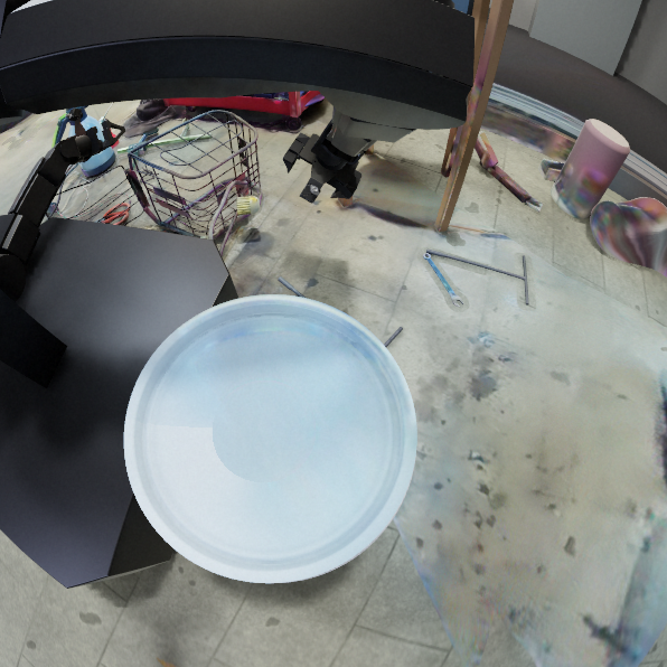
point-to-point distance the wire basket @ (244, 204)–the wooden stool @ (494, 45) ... 64.1 cm
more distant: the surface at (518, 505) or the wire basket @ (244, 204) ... the wire basket @ (244, 204)
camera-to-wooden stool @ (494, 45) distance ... 43.5 cm
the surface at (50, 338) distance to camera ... 42.0 cm
